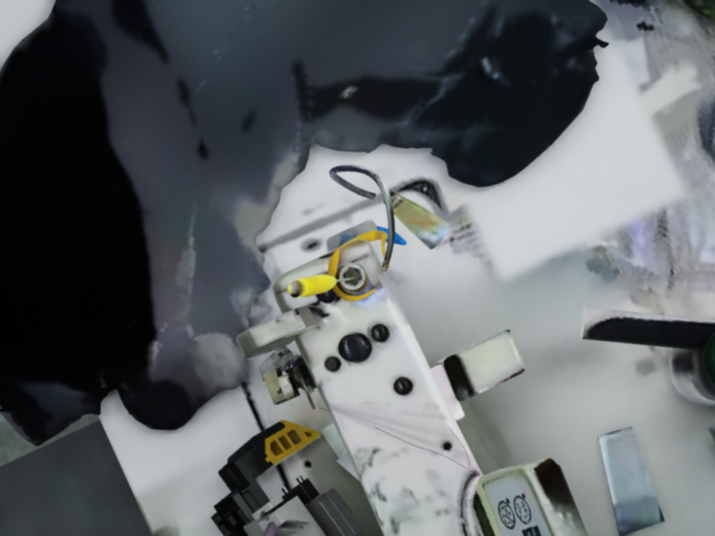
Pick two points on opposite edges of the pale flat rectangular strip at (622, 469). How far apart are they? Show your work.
Physical span ≈ 7.9 cm
Edge pixels: (610, 432), (642, 528)
Span in pixels = sqrt((642 - 610)^2 + (528 - 432)^2) = 101 px
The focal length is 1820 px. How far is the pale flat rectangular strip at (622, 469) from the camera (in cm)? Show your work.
Distance = focal length * physical span / span in pixels = 1820 * 7.9 / 101 = 142.4 cm
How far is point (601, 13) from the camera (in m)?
1.424
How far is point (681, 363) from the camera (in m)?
1.404
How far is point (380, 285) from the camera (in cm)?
120.5
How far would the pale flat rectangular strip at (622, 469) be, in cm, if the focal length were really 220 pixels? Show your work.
Distance = focal length * physical span / span in pixels = 220 * 7.9 / 101 = 17.2 cm
